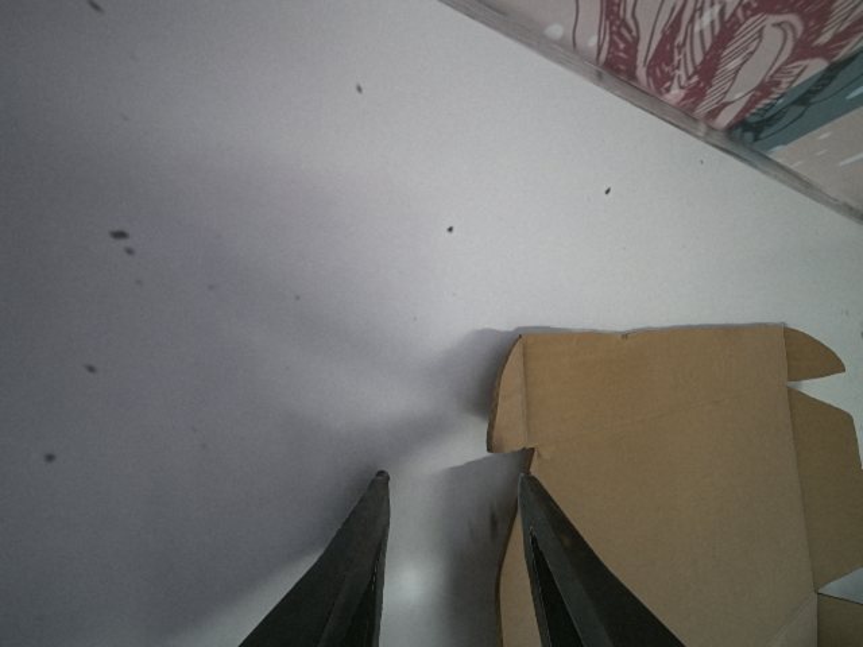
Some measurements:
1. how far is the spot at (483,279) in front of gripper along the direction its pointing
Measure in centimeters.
approximately 5.5 cm
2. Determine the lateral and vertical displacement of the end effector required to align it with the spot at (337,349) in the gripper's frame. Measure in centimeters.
left by 3.8 cm and up by 3.9 cm
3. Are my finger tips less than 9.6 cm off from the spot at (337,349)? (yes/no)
yes
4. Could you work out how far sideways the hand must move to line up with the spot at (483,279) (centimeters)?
right by 1.3 cm
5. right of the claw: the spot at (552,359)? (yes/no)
yes
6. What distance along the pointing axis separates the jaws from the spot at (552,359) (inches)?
approximately 1.9 in
